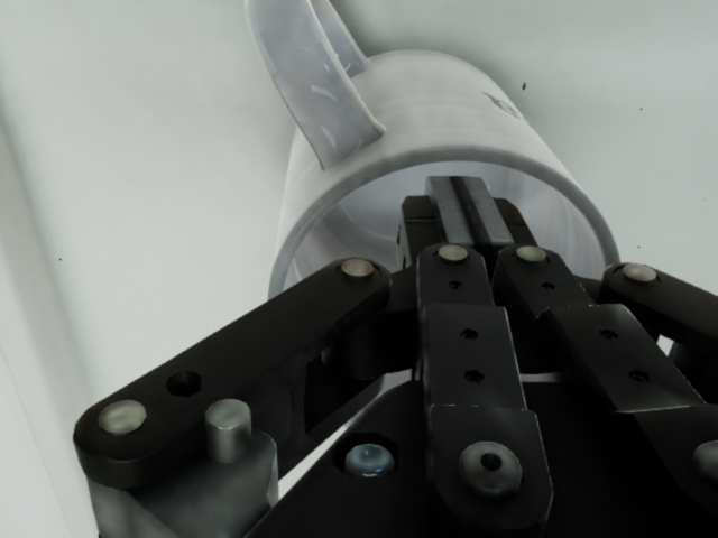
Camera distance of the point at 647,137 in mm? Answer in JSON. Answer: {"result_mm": 237}
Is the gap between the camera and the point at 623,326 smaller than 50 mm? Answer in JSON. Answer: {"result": false}
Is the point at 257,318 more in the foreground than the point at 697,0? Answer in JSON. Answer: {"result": true}
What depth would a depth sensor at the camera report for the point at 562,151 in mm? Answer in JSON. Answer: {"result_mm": 239}
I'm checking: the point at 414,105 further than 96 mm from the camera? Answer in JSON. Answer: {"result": true}
